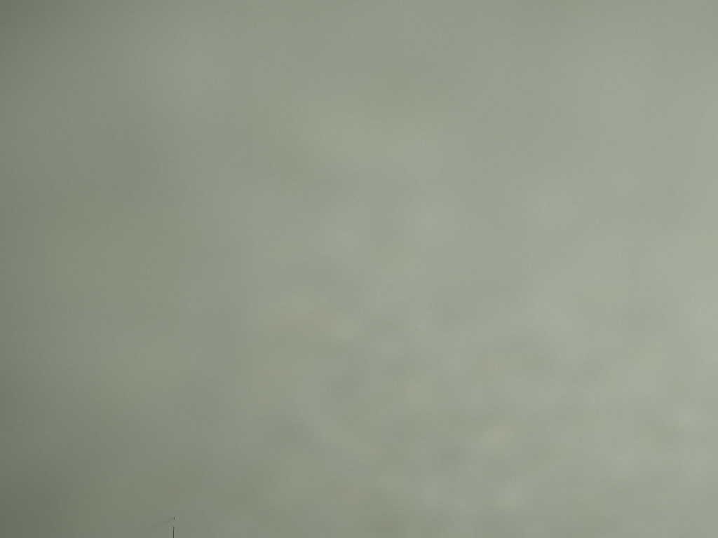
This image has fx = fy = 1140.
Q: Pick the farther one: pixel column 478, row 495 or pixel column 306, row 30.
(1) pixel column 306, row 30
(2) pixel column 478, row 495
A: (2)
Q: I'd like to know the distance between pixel column 478, row 495 and pixel column 583, row 342.
(1) 0.3 meters
(2) 0.6 meters
A: (2)
Q: Give me the depth of pixel column 280, row 159.
(1) 3.3 meters
(2) 1.5 meters
A: (1)
Q: What depth does the camera see pixel column 547, row 269 at?
(1) 3.6 meters
(2) 5.5 meters
(3) 8.3 meters
(4) 12.7 meters
A: (1)
Q: What's the straight distance from pixel column 280, row 159 over to pixel column 94, row 279?
(1) 1.4 meters
(2) 0.6 meters
A: (2)
Q: Estimate the distance from the camera to pixel column 318, row 381.
(1) 1.4 meters
(2) 3.6 meters
(3) 2.2 meters
A: (2)
Q: Distance from pixel column 318, row 381 to pixel column 306, row 30?
(1) 0.7 meters
(2) 1.1 meters
(3) 2.6 meters
(4) 1.7 meters
A: (2)
Q: What distance is pixel column 94, row 279 from the camera at?
(1) 5.8 meters
(2) 3.3 meters
A: (2)
